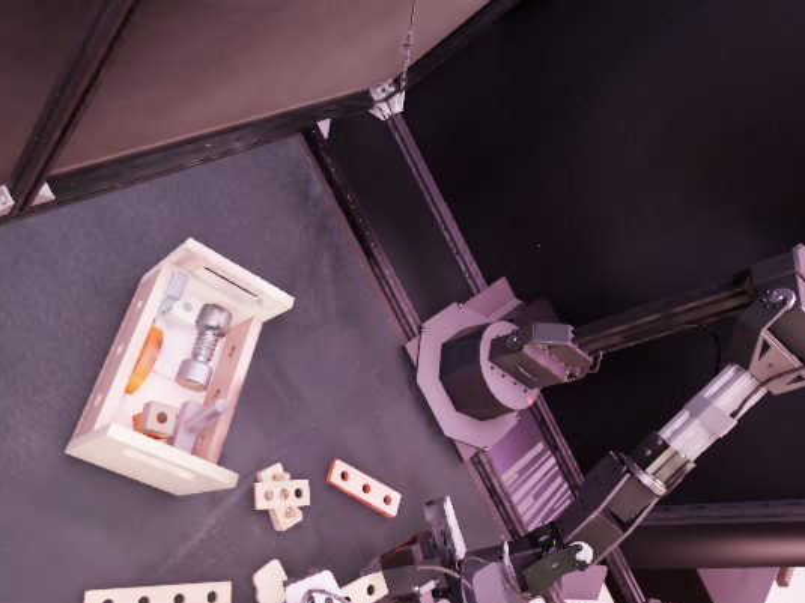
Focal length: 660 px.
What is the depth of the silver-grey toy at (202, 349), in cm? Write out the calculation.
True span ≈ 9.4 cm
Endpoints: (189, 389), (218, 305)
Span in the image = √((218 - 189)² + (389 - 305)²) = 89 px
Distance = focal length × true span / span in the image = 660 × 9.4 / 89 = 69.7 cm
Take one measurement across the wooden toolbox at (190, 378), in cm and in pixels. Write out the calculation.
True span ≈ 23.0 cm
Endpoints: (144, 482), (240, 266)
Span in the image = √((240 - 144)² + (482 - 266)²) = 236 px
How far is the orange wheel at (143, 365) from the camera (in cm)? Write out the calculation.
True span ≈ 6.8 cm
Endpoints: (132, 393), (159, 327)
Span in the image = √((159 - 132)² + (393 - 327)²) = 71 px
Distance = focal length × true span / span in the image = 660 × 6.8 / 71 = 63.2 cm
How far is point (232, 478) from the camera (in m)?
0.59
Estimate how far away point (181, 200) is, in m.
0.78
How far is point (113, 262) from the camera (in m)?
0.71
